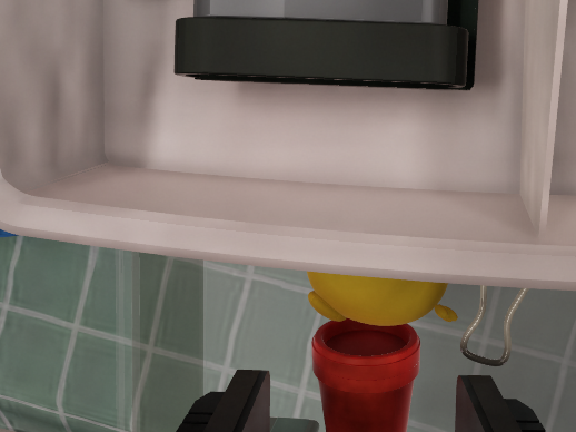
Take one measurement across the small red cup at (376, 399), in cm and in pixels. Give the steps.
Actual size ≈ 2.2 cm
Opposite edges: (321, 399), (411, 399)
Apparent size = 411 − 321 = 90 px
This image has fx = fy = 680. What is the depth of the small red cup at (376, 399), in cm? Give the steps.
Distance = focal length × actual size ÷ apparent size = 680 × 2.2 ÷ 90 = 16.6 cm
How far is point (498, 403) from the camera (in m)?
0.131
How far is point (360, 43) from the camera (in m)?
0.103
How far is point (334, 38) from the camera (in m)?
0.103
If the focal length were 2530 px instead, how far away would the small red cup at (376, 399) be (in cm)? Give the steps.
Distance = focal length × actual size ÷ apparent size = 2530 × 2.2 ÷ 90 = 61.8 cm
